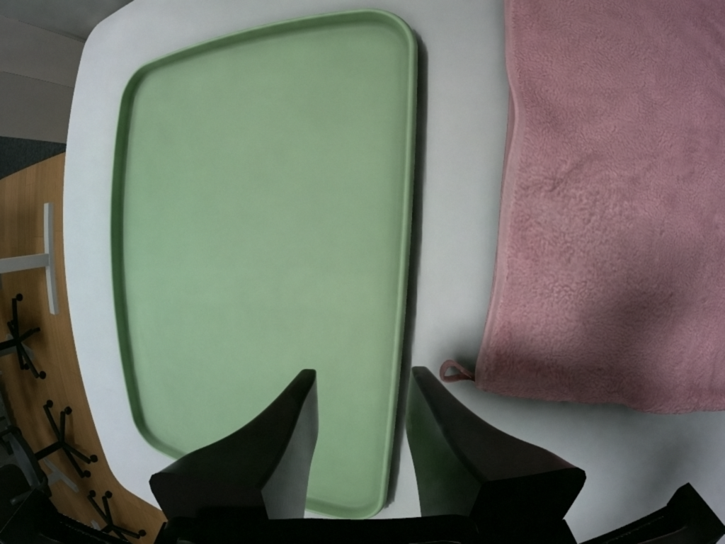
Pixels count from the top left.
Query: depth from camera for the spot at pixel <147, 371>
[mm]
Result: Approximately 277 mm.
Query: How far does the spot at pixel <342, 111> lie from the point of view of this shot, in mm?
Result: Somewhere near 201 mm.
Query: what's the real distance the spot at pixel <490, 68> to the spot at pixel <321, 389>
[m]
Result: Looks like 0.237 m.
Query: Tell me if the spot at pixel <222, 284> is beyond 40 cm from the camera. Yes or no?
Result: no
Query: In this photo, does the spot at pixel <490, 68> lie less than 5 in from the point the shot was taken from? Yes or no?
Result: no
